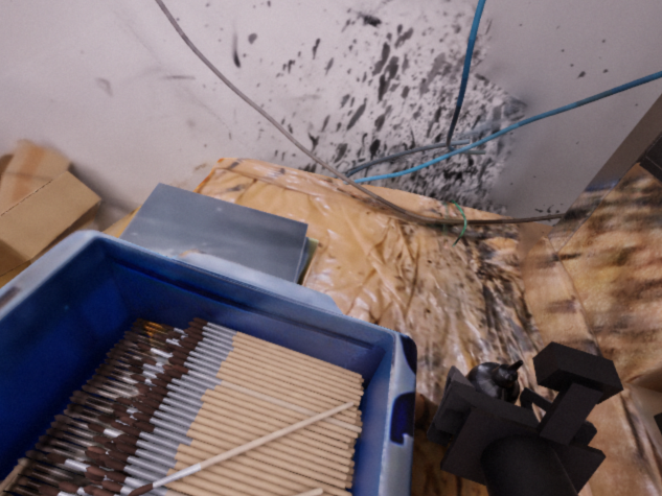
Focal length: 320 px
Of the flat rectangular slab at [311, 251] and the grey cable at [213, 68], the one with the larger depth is the grey cable.
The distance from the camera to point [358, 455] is 316mm.
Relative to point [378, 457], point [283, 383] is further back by 93mm.
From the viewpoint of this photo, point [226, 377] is 327mm away.
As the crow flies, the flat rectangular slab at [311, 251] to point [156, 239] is 236mm.
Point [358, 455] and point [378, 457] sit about 89mm from each other.
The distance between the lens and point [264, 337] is 366mm.
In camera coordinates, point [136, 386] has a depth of 337mm.
